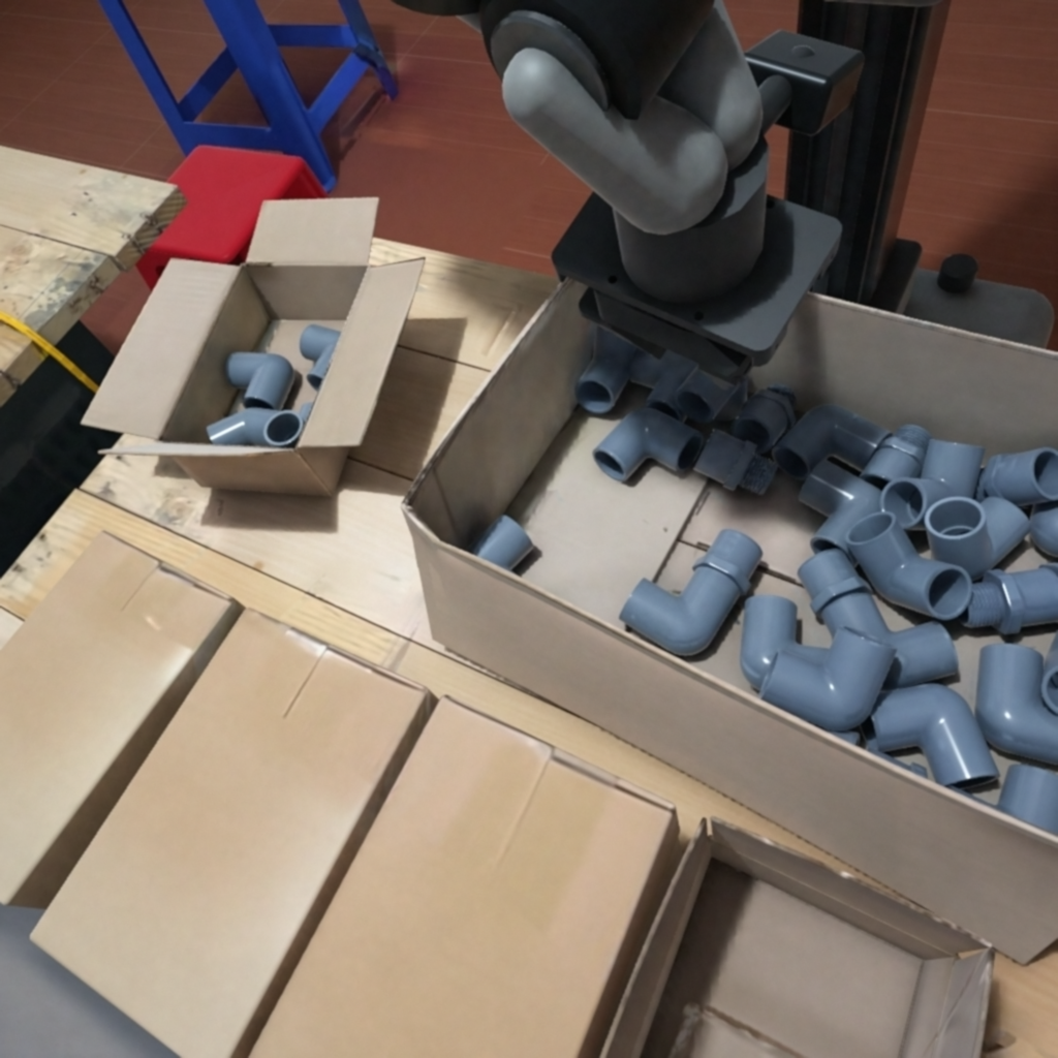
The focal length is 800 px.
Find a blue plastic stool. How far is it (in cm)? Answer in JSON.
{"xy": [280, 93], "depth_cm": 148.5}
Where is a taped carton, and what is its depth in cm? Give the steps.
Pixel: (462, 960)
Edge pixels: (346, 874), (613, 1003)
Apparent size = sqrt((613 - 346)^2 + (1003 - 874)^2) = 297 px
Actual size ≈ 10.7 cm
Distance from the camera = focal length * actual size / apparent size = 800 * 10.7 / 297 = 28.8 cm
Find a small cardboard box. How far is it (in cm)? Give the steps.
Pixel: (310, 277)
Edge pixels: (201, 486), (308, 199)
Apparent size = sqrt((308 - 201)^2 + (486 - 199)^2) = 306 px
Actual size ≈ 22.1 cm
Distance from the camera = focal length * actual size / apparent size = 800 * 22.1 / 306 = 57.8 cm
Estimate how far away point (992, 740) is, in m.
0.357
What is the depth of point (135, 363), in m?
0.541
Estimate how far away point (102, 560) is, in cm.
39.8
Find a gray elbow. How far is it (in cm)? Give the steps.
Pixel: (837, 680)
Edge pixels: (806, 720), (846, 626)
Apparent size = sqrt((846 - 806)^2 + (720 - 626)^2) = 102 px
Actual size ≈ 4.7 cm
Distance from the camera = focal length * actual size / apparent size = 800 * 4.7 / 102 = 36.9 cm
